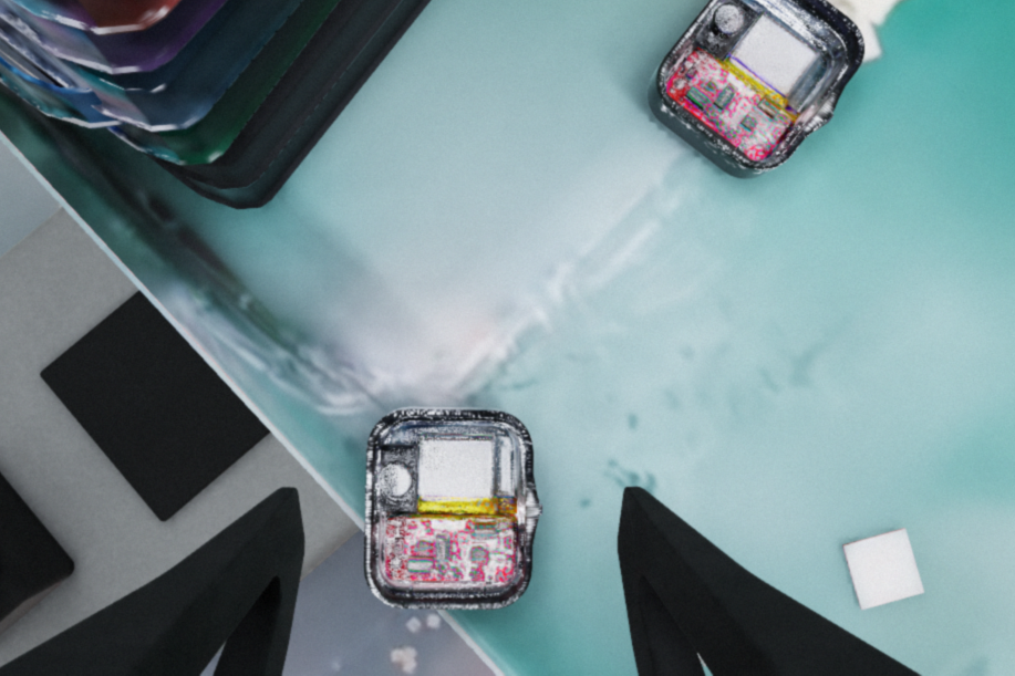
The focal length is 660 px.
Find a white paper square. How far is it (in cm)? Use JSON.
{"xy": [890, 553], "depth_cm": 15.8}
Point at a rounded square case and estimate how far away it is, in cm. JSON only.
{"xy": [445, 531], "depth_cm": 15.1}
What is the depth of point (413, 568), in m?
0.150
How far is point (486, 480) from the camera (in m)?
0.153
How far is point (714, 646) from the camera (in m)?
0.075
